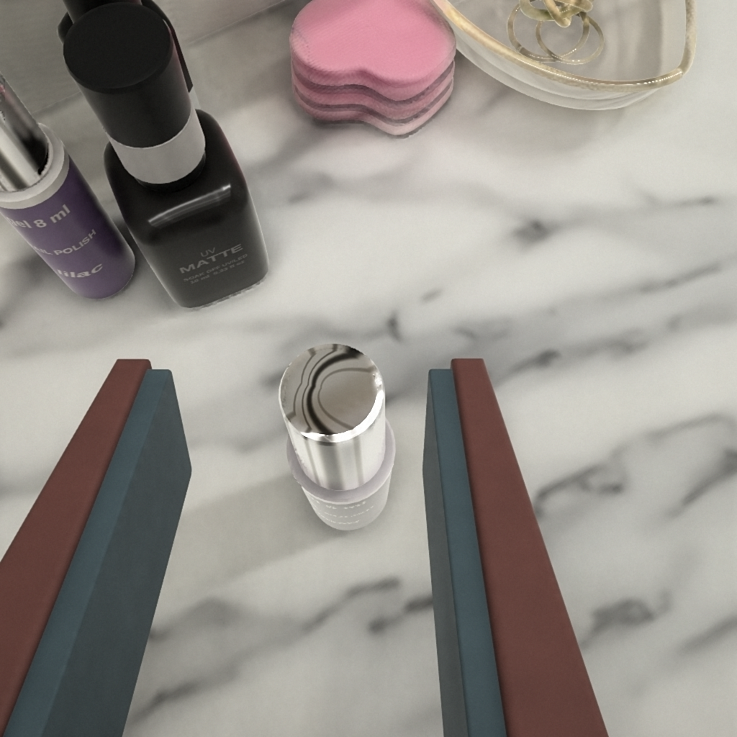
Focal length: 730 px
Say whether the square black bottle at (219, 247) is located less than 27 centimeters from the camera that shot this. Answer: Yes.
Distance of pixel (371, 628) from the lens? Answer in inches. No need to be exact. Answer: 7 inches.
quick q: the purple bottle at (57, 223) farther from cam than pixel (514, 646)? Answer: Yes.
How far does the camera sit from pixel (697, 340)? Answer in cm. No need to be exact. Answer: 20 centimeters.
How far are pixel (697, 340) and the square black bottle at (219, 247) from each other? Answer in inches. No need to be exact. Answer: 5 inches.
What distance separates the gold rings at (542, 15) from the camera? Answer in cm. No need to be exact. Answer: 22 centimeters.
